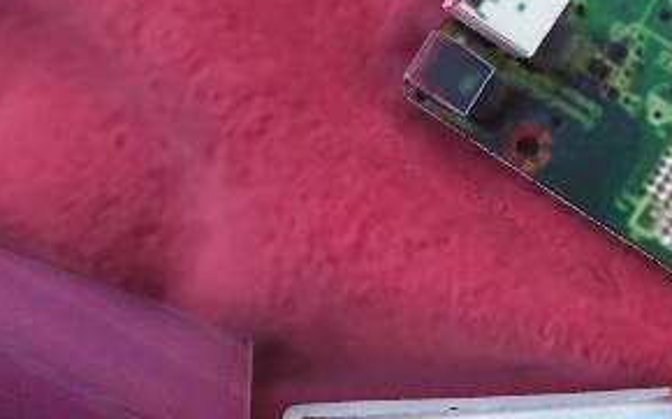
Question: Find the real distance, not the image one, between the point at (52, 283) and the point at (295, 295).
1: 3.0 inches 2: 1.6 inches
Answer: 2: 1.6 inches

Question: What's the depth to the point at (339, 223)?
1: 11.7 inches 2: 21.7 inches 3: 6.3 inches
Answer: 1: 11.7 inches

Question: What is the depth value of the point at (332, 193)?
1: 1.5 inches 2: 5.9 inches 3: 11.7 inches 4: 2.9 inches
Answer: 3: 11.7 inches

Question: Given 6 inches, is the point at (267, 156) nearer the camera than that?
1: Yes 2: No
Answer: 2: No

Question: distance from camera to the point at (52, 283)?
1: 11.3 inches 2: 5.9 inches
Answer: 1: 11.3 inches

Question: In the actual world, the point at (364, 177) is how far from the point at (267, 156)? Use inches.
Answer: 0.7 inches.

